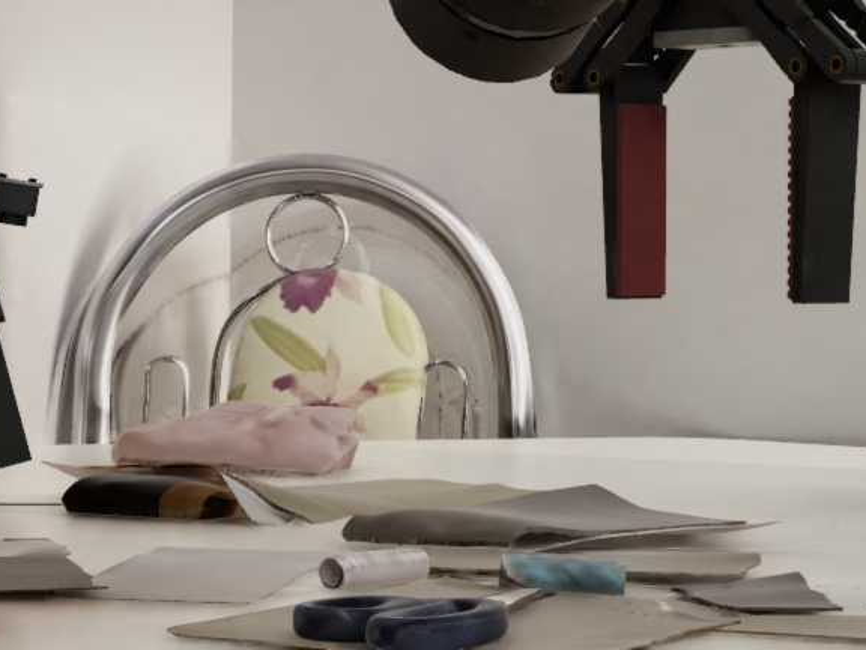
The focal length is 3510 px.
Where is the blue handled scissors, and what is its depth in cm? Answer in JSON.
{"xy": [331, 616], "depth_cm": 129.8}
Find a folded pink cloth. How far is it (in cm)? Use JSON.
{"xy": [244, 443], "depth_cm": 213.4}
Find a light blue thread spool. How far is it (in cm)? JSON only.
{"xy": [525, 574], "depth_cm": 147.8}
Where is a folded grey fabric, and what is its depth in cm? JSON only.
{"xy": [564, 510], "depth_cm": 177.8}
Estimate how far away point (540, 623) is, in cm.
136.6
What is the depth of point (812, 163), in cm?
119.0
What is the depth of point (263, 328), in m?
2.561
